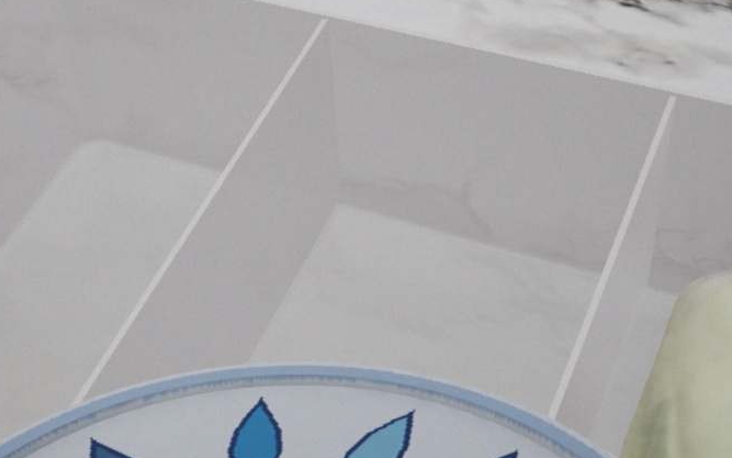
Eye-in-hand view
lens-to-spot at pixel (x=716, y=8) distance: 372 mm
the spot at pixel (x=721, y=13) vs the spot at pixel (x=357, y=435) nearer: The spot at pixel (x=357, y=435)
camera-to-spot at pixel (x=657, y=41) distance: 365 mm
